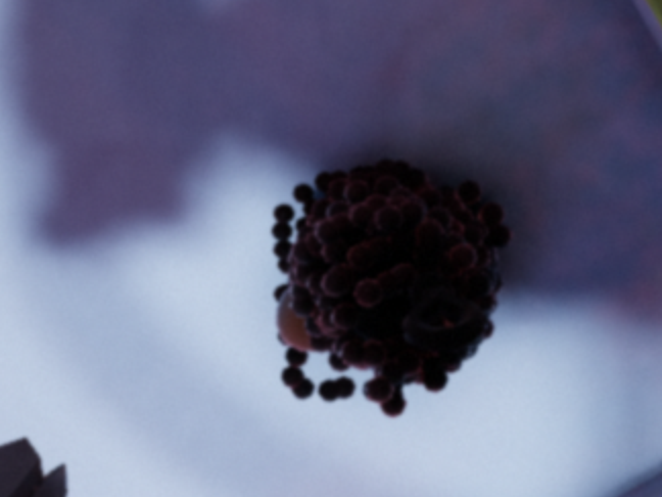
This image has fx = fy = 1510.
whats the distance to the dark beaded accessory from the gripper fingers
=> ~0.04 m.
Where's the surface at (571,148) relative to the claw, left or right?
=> Right.
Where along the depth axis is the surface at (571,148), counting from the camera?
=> ~0.21 m.
